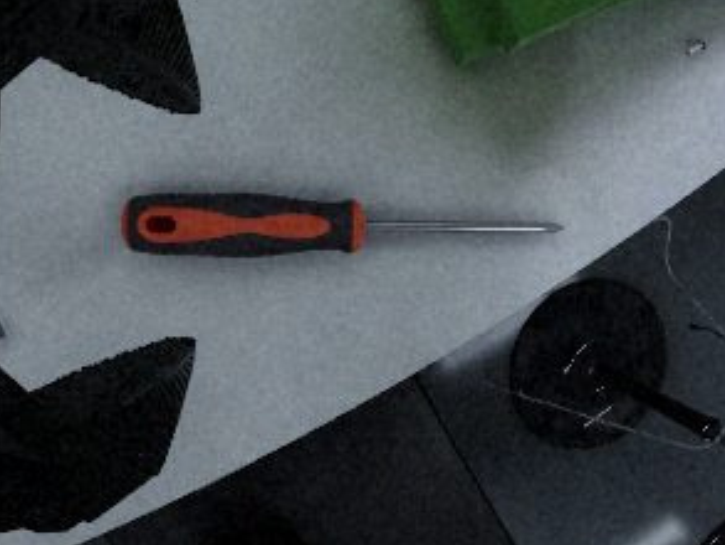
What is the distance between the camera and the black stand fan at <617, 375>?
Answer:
about 1100 mm
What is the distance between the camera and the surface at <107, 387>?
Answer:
about 146 mm
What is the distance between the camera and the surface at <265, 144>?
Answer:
about 255 mm
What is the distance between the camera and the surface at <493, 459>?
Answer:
about 1243 mm
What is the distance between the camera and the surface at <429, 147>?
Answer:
about 260 mm
